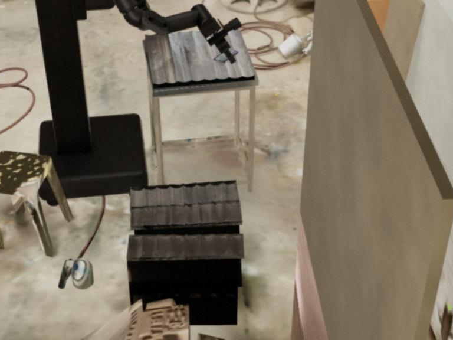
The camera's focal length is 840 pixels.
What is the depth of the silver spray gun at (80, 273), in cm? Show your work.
Physical size ≈ 15.2 cm
Endpoints: (61, 273), (93, 273)
Size in the image = 93 − 61 = 32 px
Distance from the camera = focal length × physical size / size in the image = 840 × 15.2 / 32 = 399.0 cm
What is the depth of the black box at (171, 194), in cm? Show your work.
Physical size ≈ 48.5 cm
Endpoints: (130, 199), (237, 188)
Size in the image = √((237 − 130)² + (199 − 188)²) = 108 px
Distance from the camera = focal length × physical size / size in the image = 840 × 48.5 / 108 = 377.2 cm
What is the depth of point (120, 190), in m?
4.280
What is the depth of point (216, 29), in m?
3.729
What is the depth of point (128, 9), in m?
3.601
